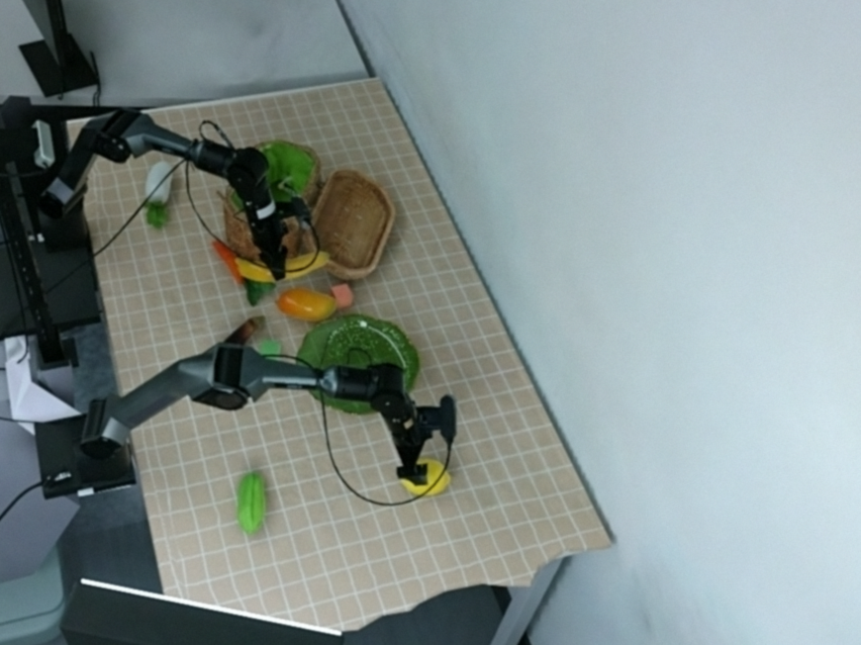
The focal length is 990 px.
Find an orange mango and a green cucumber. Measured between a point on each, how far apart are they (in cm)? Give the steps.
Orange mango: pixel (300, 303), depth ≈ 201.0 cm
Green cucumber: pixel (248, 502), depth ≈ 173.5 cm
Difference in the image plane ≈ 37.6 cm
Depth difference = 201.0 − 173.5 = 27.5 cm
Straight-line distance = √(difference in the image plane² + depth difference²) = √(37.6² + 27.5²) = 46.6 cm
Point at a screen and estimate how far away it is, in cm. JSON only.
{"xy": [62, 48], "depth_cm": 244.6}
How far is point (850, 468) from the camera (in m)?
1.18
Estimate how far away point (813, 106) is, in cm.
111.9
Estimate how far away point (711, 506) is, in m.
1.49
